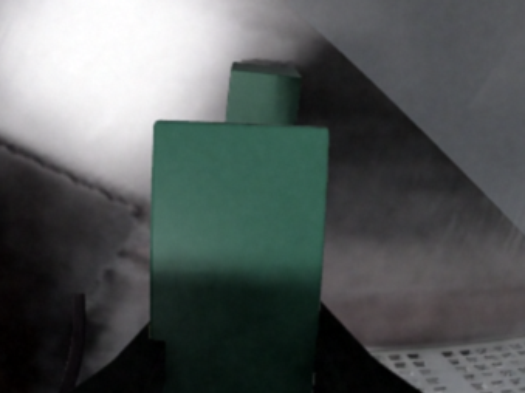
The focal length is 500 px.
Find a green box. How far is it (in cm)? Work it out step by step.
Position in the image: (251, 353)
Endpoints: (150, 322), (319, 328)
Apparent size = √((319 − 150)² + (328 − 322)²) = 169 px
Real size ≈ 3.1 cm
Depth = focal length × real size ÷ apparent size = 500 × 3.1 ÷ 169 = 9.2 cm
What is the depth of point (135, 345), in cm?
8.3
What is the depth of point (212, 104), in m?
0.238
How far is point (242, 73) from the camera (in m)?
0.203
